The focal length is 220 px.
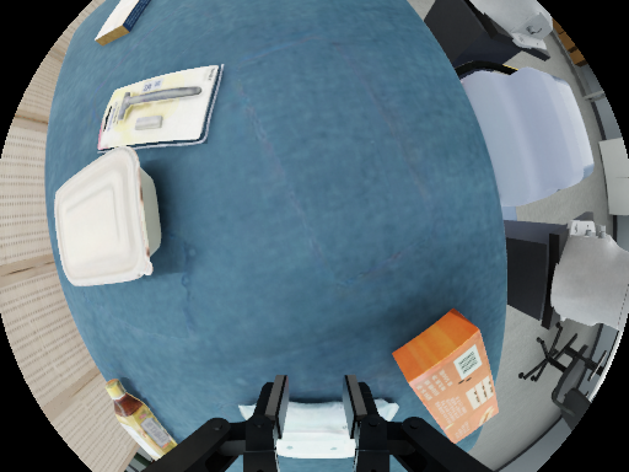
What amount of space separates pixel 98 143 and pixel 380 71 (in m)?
0.372

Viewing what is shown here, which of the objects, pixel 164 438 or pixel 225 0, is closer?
pixel 225 0

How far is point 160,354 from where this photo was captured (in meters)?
0.220

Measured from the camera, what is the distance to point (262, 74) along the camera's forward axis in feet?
0.616

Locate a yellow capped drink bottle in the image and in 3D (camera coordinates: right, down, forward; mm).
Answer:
[146, 423], at (-284, 317, 202)

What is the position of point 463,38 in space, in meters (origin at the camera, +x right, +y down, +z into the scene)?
(0.273, -0.360, 0.225)

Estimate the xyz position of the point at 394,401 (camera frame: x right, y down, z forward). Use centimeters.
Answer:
(10.8, 22.3, 22.9)

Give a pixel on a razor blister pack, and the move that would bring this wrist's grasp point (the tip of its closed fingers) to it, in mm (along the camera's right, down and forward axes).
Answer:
(159, 98), offset (-176, -249, 63)

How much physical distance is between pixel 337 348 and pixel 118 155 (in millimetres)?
294

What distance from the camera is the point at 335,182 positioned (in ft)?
0.658

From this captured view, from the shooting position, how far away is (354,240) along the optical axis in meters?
0.206

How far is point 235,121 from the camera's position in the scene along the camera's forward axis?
19.3 cm

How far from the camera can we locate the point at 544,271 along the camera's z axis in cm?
21.8

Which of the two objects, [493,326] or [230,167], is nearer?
[230,167]

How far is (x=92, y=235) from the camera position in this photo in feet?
0.486

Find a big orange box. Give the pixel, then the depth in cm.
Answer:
[463, 386], 17.0 cm

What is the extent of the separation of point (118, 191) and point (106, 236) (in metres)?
0.048

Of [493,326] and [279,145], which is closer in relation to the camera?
[279,145]

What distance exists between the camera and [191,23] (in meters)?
0.174

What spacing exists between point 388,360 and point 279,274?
0.530 ft
